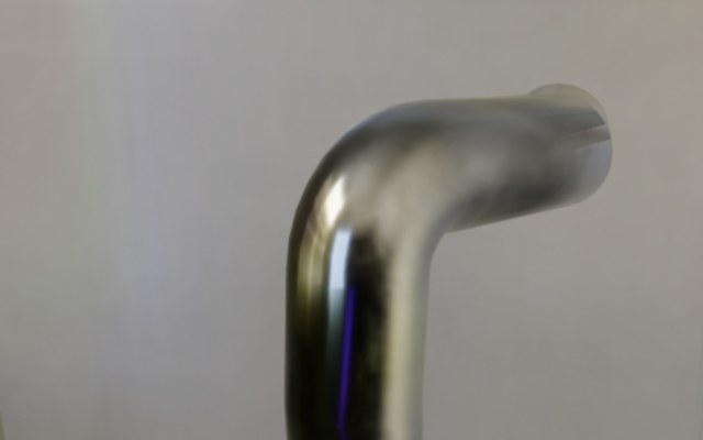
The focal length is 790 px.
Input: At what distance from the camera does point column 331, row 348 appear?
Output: 3.8 inches
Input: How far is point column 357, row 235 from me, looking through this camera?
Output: 3.7 inches
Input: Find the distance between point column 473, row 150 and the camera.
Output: 4.0 inches
